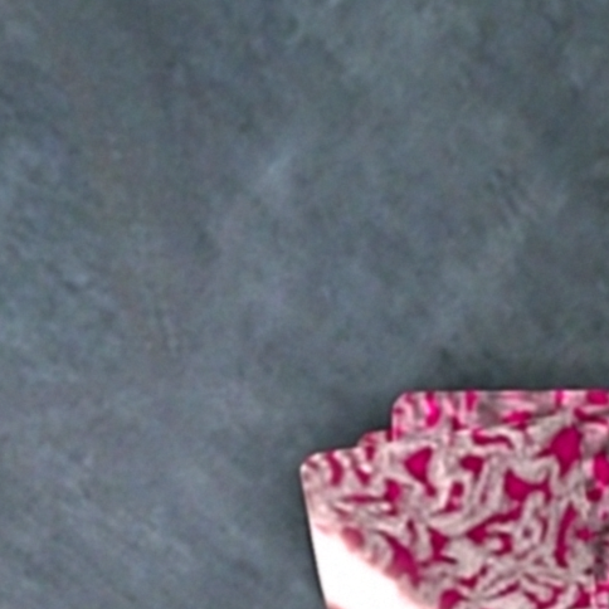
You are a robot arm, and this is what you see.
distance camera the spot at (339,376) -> 12.0 cm.
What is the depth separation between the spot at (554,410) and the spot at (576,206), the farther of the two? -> 2.8 cm.
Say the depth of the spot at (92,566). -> 12.7 cm.
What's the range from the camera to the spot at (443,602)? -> 8.3 cm.
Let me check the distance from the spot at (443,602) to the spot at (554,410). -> 4.6 cm.
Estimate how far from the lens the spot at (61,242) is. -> 13.9 cm.
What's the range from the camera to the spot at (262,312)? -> 12.6 cm.
